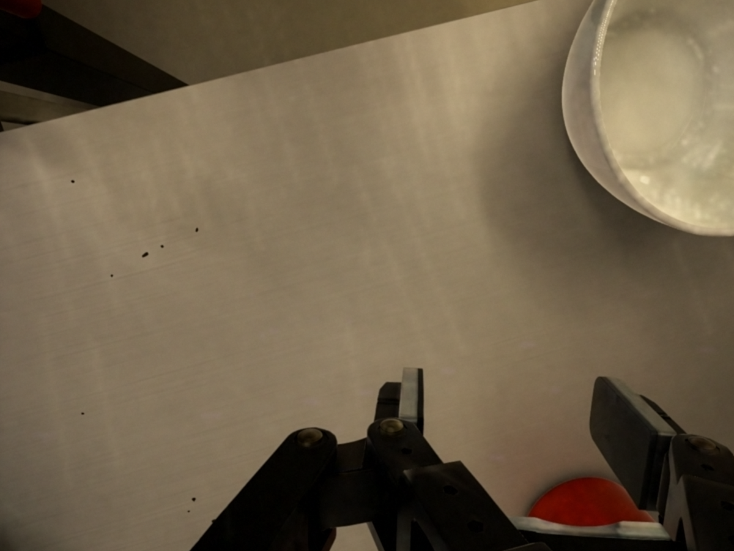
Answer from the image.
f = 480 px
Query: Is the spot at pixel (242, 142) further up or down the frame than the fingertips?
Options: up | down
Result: up
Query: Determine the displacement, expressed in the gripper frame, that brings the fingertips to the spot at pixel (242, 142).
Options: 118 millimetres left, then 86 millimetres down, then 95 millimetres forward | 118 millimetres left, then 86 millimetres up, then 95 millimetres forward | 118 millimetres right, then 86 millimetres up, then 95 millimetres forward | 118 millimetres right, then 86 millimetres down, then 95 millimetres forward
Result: 118 millimetres left, then 86 millimetres up, then 95 millimetres forward
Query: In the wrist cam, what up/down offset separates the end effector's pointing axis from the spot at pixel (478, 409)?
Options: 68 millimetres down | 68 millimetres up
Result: 68 millimetres down
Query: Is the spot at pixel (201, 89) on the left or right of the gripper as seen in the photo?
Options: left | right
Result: left
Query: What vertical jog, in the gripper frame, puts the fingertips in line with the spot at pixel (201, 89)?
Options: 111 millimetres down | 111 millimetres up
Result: 111 millimetres up
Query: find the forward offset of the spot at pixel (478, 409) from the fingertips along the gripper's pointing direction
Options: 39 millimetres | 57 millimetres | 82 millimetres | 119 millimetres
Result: 119 millimetres
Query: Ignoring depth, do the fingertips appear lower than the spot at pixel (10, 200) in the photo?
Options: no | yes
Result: yes
